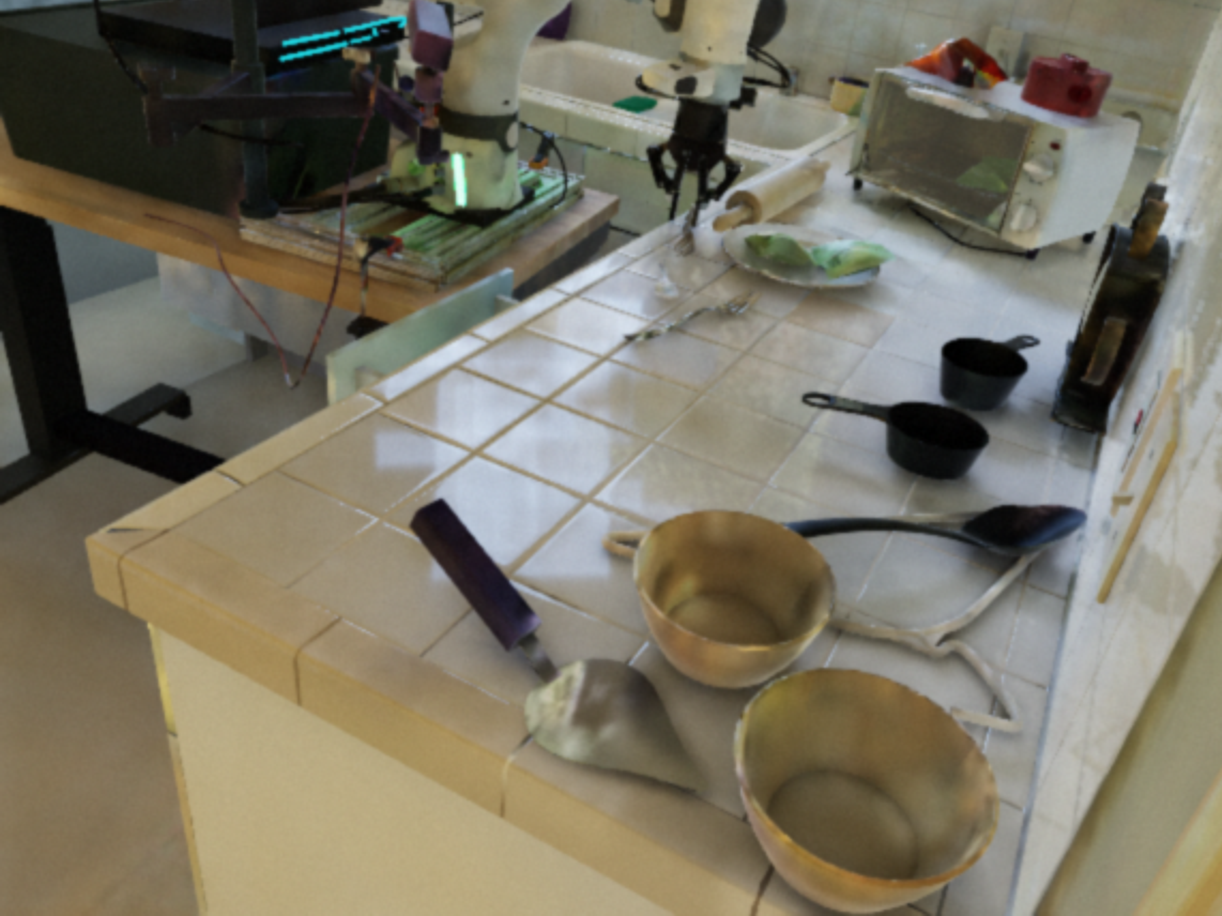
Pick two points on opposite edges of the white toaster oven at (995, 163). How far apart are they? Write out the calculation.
Actual size ~ 42.1 cm
Edges: (858, 122), (1114, 199)
Size in the image = sqrt((1114 - 858)**2 + (199 - 122)**2) = 267 px
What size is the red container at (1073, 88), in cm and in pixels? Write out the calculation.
Actual size ~ 11.8 cm
Edges: (1027, 71), (1104, 97)
Size in the image = sqrt((1104 - 1027)**2 + (97 - 71)**2) = 81 px
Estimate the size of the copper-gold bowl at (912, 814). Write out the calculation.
Actual size ~ 13.7 cm
Edges: (807, 669), (922, 898)
Size in the image = sqrt((922 - 807)**2 + (898 - 669)**2) = 256 px
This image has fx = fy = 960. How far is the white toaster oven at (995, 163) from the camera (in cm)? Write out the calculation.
Distance = focal length * actual size / size in the image = 960 * 42.1 / 267 = 151.4 cm
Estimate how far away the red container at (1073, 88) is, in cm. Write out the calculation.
Distance = focal length * actual size / size in the image = 960 * 11.8 / 81 = 139.9 cm
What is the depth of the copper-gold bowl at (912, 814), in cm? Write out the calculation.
Distance = focal length * actual size / size in the image = 960 * 13.7 / 256 = 51.4 cm
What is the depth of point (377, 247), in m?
1.257
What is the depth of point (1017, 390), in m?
1.060
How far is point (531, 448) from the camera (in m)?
0.828
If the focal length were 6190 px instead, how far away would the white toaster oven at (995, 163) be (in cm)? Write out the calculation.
Distance = focal length * actual size / size in the image = 6190 * 42.1 / 267 = 976.0 cm
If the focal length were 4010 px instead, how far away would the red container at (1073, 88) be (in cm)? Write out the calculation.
Distance = focal length * actual size / size in the image = 4010 * 11.8 / 81 = 584.2 cm
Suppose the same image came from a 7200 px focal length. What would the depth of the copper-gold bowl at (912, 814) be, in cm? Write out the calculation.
Distance = focal length * actual size / size in the image = 7200 * 13.7 / 256 = 385.3 cm
